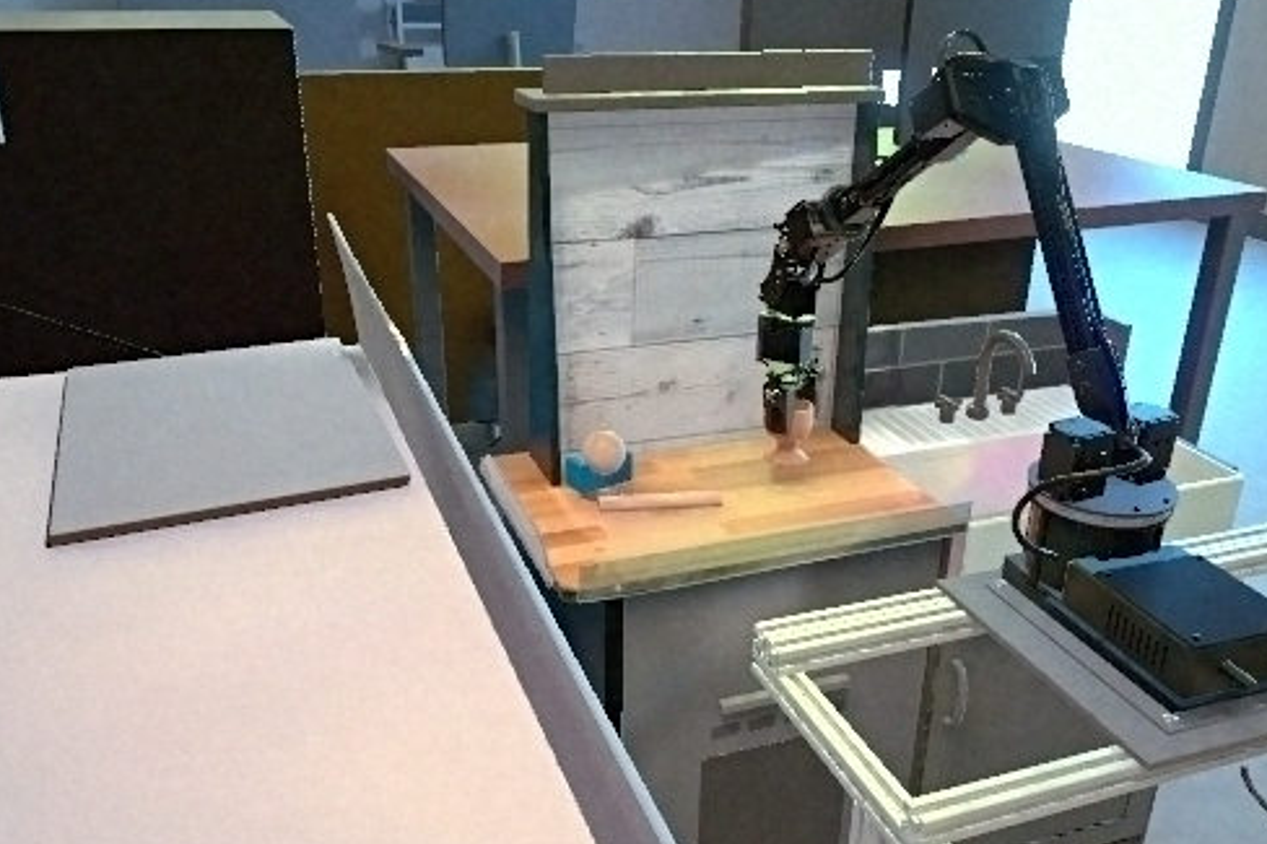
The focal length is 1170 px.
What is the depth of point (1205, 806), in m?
1.548
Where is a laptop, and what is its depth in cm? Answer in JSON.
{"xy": [242, 460], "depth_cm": 76.3}
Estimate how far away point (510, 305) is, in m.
1.359
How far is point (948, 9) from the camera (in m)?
1.878
